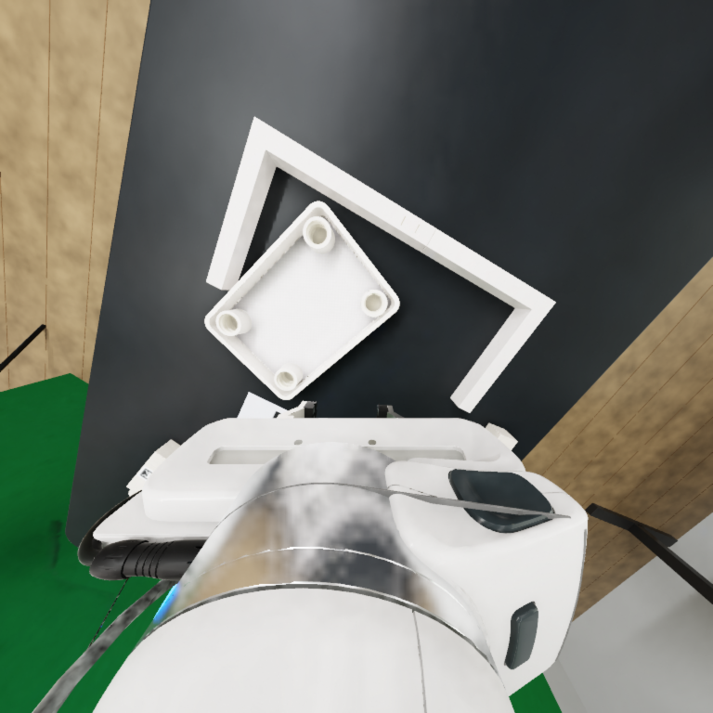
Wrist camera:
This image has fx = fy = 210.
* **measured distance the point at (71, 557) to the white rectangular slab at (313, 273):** 46.3 inches
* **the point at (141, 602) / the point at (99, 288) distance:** 60.8 inches
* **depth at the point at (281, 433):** 5.4 inches
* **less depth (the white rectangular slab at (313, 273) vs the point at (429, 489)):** the point at (429, 489)
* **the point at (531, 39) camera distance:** 8.2 inches
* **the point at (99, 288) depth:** 39.4 inches
